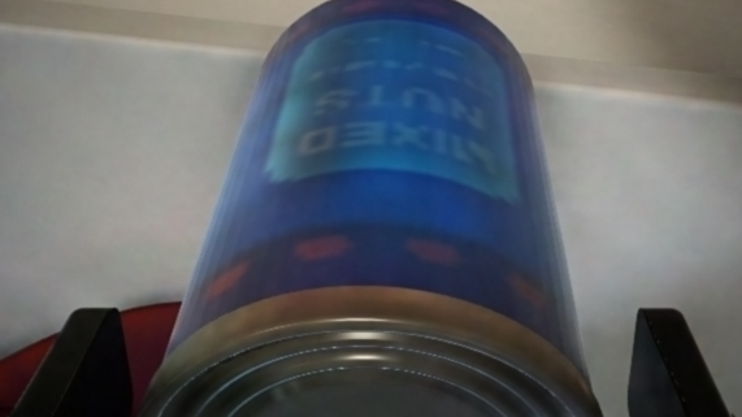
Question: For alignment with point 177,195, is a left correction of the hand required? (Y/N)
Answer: Y

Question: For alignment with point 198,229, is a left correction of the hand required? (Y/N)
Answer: Y

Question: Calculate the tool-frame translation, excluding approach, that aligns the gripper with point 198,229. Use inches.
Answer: Move 2.2 in to the left and 1.1 in down.

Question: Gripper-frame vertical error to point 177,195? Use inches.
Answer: In the gripper's own frame, the vertical correction needed to align with point 177,195 is 0.6 in down.

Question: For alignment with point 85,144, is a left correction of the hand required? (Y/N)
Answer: Y

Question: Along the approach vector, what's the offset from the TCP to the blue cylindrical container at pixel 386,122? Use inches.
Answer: Something like 0.4 in.

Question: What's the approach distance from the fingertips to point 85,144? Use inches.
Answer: Approx. 3.2 in.

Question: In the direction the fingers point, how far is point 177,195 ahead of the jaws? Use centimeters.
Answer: Something like 8.4 cm.

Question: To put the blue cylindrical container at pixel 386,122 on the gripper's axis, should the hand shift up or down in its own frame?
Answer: It's up.

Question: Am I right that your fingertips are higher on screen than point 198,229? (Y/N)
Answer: N.

